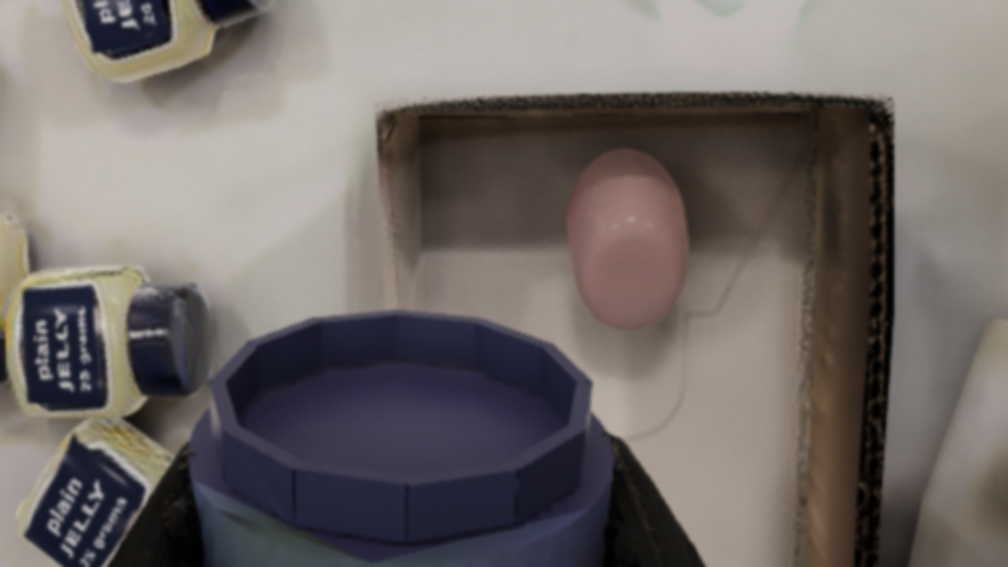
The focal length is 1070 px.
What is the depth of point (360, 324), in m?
0.110
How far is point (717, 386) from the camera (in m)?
0.292
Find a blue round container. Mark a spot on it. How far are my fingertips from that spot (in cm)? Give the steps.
Where the fingertips would meet: at (404, 464), depth ≈ 10.9 cm
Blue round container: at (364, 432), depth ≈ 9.8 cm
Forward = object depth − fingertip depth = 9.8 − 10.9 = -1.1 cm
Right of the fingertips ≈ -0.4 cm
Down from the fingertips ≈ -0.5 cm
Straight-line distance = √(forward² + right² + down²) = √((-1.1)² + (-0.4)² + (-0.5)²) = 1.3 cm
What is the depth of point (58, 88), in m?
0.318
